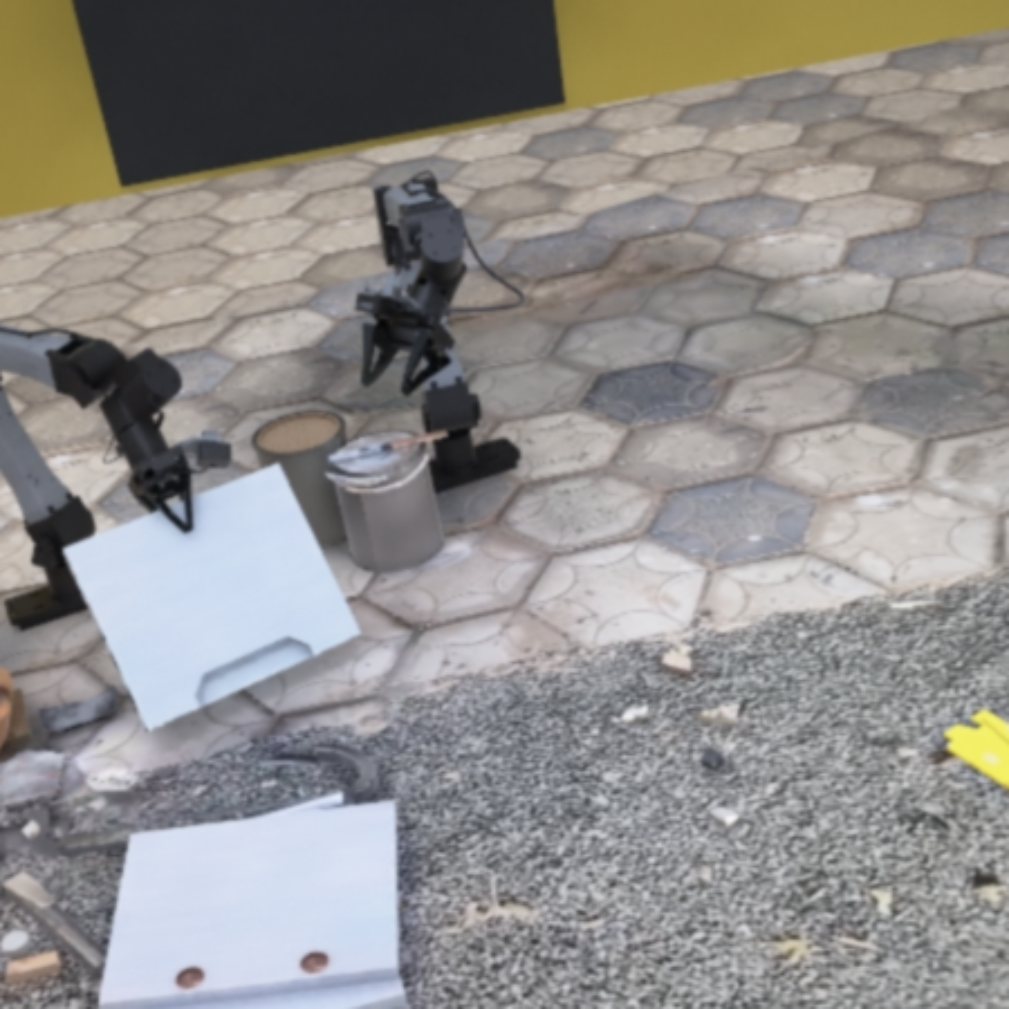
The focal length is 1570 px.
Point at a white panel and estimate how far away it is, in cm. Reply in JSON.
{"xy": [146, 613], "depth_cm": 200.1}
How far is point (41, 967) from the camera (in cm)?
167.3
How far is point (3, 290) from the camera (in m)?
3.684
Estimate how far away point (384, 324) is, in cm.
213.4
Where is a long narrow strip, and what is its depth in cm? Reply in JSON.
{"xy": [90, 956], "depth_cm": 166.6}
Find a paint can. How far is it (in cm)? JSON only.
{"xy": [377, 525], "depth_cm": 223.1}
